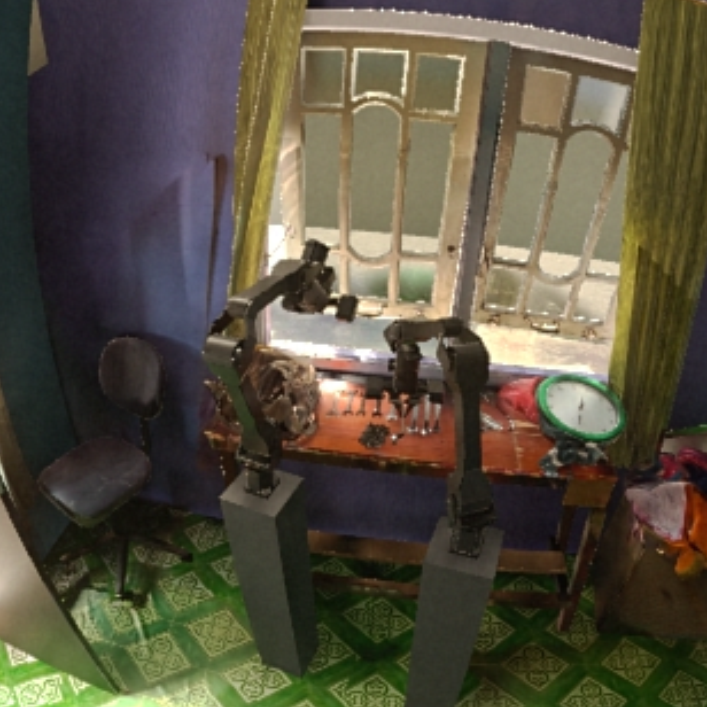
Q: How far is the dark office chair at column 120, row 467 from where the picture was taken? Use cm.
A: 160 cm.
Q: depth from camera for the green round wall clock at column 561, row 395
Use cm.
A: 139 cm.
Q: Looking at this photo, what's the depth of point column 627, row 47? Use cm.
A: 106 cm.
